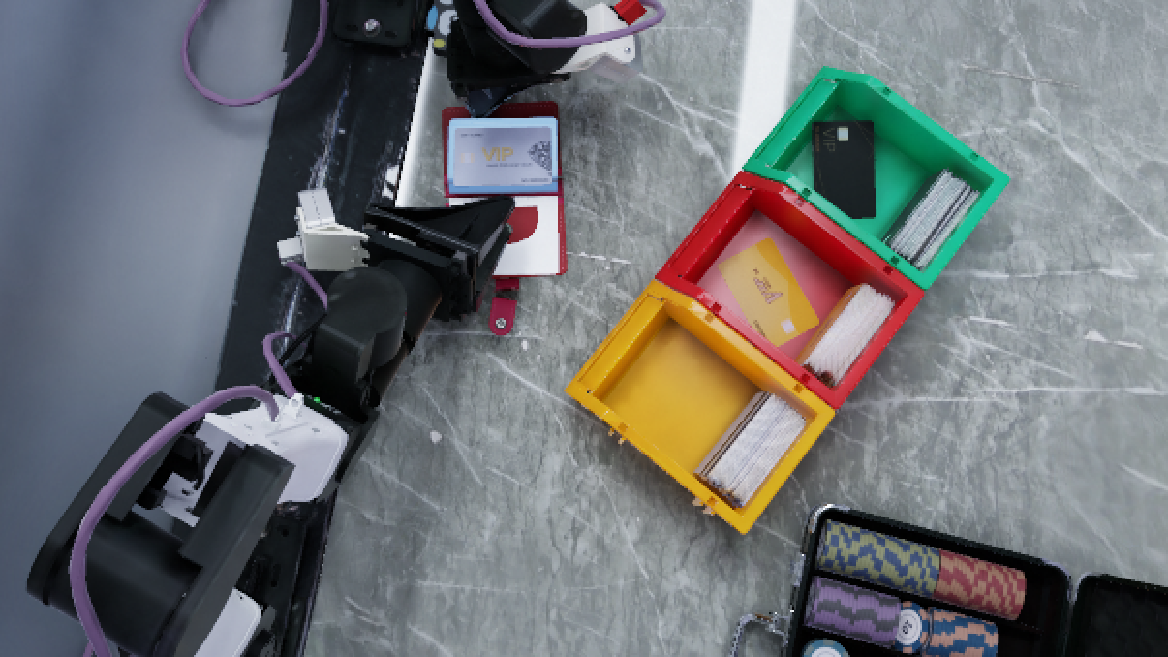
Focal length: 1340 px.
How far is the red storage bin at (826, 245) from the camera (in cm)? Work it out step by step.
True size ≈ 18.6 cm
Edges: (701, 217), (881, 352)
Size in pixels = sqrt((881 - 701)^2 + (352 - 217)^2) = 225 px
Distance = focal length * true size / size in pixels = 1340 * 18.6 / 225 = 110.8 cm
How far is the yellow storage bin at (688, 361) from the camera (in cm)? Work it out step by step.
True size ≈ 18.6 cm
Edges: (608, 333), (788, 476)
Size in pixels = sqrt((788 - 608)^2 + (476 - 333)^2) = 230 px
Distance = focal length * true size / size in pixels = 1340 * 18.6 / 230 = 108.4 cm
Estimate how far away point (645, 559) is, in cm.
110.3
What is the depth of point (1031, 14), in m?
1.217
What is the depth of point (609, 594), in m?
1.096
